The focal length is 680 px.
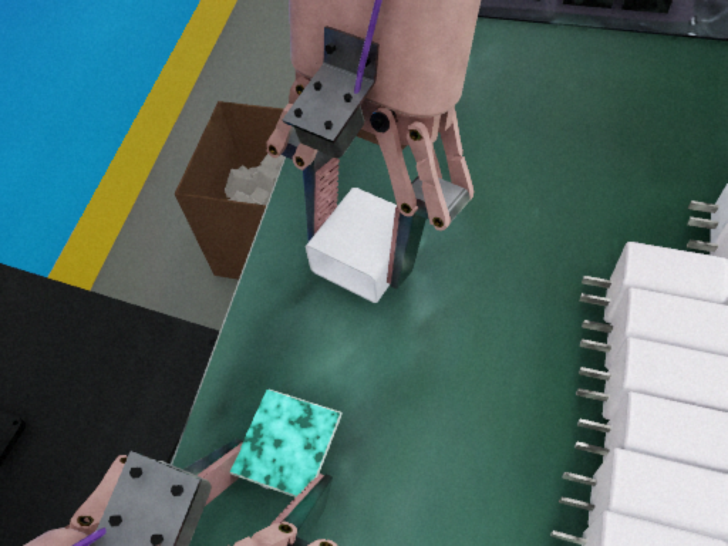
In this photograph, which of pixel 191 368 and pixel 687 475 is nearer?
pixel 687 475

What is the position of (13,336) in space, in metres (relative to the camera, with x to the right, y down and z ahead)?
(-0.486, 0.088, 0.938)

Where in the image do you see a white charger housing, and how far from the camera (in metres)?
(340, 253), 0.385 metres

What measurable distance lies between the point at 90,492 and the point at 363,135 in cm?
66.8

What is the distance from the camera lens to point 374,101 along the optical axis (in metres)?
0.309

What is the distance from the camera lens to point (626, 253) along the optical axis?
1.193 ft

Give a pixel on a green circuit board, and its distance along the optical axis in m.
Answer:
(289, 424), 0.349 m

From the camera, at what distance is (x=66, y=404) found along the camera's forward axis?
877 mm

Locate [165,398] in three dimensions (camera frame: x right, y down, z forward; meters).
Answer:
(-0.255, 0.162, 0.871)

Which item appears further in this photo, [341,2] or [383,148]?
[383,148]

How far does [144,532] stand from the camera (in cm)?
21.8

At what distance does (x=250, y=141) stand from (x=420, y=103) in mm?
1057

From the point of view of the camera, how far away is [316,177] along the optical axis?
0.374 meters

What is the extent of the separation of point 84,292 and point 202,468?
733mm

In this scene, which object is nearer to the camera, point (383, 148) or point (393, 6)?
point (393, 6)

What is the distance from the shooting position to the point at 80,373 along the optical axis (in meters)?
0.900

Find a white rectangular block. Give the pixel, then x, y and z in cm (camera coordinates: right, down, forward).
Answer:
[629,423], at (12.3, 7.0, 31.4)

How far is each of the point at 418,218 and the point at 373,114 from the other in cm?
6.7

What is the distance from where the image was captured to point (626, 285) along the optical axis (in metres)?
0.356

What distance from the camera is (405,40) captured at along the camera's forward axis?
0.280 meters
